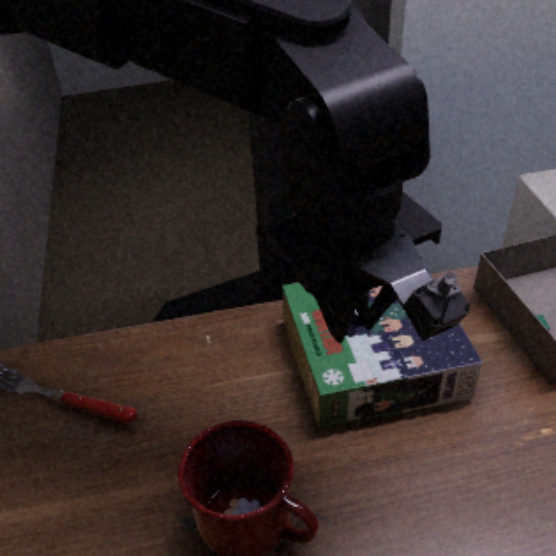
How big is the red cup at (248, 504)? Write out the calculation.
Actual size ≈ 11.2 cm
Edge pixels: (217, 423), (267, 552)
Apparent size = √((267 − 217)² + (552 − 423)²) = 138 px
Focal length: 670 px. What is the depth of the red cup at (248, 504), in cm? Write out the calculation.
Depth = focal length × actual size ÷ apparent size = 670 × 11.2 ÷ 138 = 54.4 cm
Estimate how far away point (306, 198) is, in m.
0.403
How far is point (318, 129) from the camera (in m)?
0.363
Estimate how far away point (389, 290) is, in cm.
46.4
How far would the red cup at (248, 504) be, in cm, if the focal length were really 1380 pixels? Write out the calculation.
Depth = focal length × actual size ÷ apparent size = 1380 × 11.2 ÷ 138 = 112.0 cm
